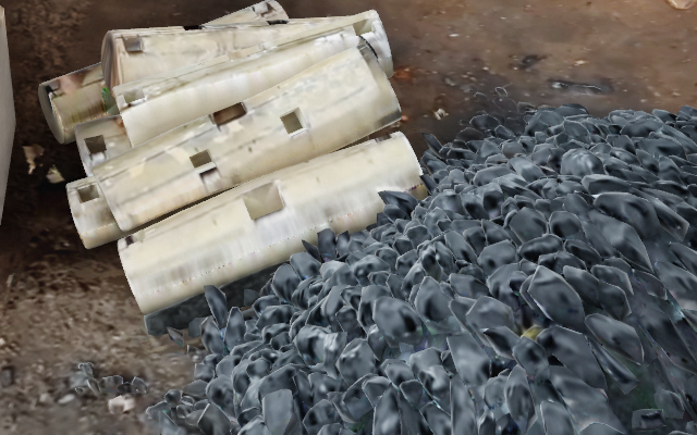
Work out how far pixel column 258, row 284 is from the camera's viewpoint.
1.62 m.
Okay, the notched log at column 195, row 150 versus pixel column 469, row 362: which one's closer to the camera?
Pixel column 469, row 362.
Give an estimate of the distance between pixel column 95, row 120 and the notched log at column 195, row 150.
0.18 m.
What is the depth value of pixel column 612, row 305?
1.36 m.
